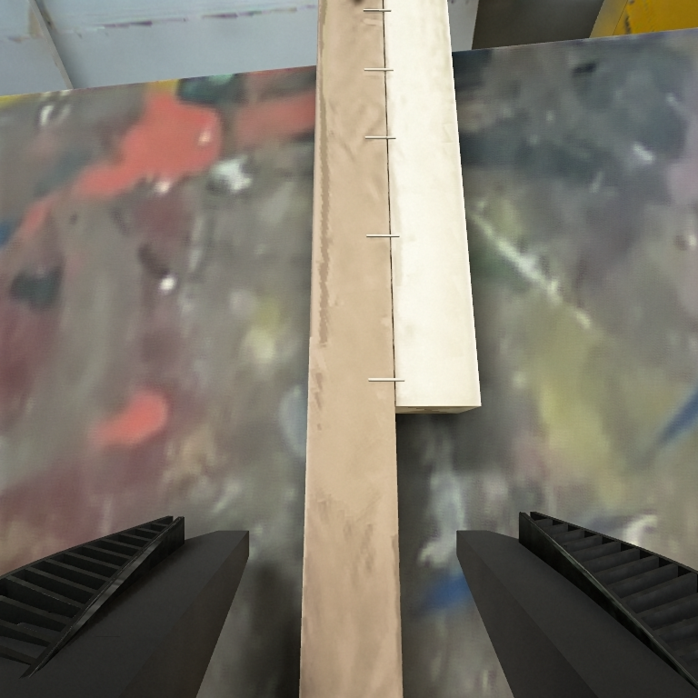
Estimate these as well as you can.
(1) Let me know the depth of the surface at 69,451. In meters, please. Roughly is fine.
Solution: 0.13
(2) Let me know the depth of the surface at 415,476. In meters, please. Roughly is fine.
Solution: 0.13
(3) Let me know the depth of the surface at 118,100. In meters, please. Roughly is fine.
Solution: 0.17
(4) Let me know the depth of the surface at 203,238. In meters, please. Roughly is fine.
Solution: 0.15
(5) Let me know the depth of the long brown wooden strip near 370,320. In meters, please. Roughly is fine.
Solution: 0.12
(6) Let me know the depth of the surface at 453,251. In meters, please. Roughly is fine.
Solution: 0.12
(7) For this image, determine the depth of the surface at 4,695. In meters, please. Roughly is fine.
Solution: 0.05
